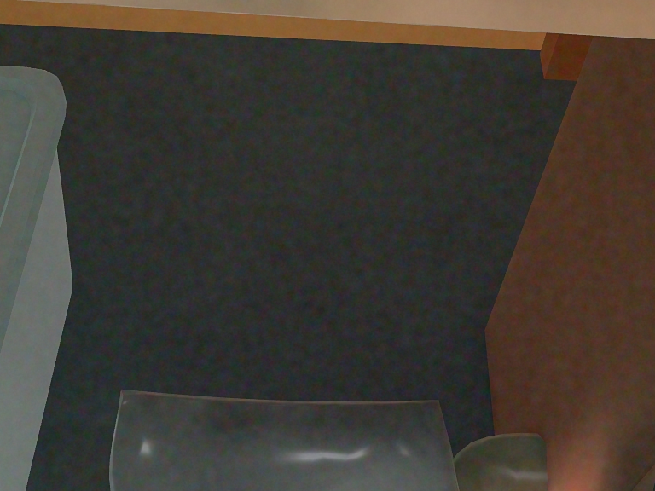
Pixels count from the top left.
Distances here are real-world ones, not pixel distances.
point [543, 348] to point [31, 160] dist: 0.454 m
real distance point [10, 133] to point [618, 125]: 0.499 m
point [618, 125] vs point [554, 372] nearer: point [618, 125]
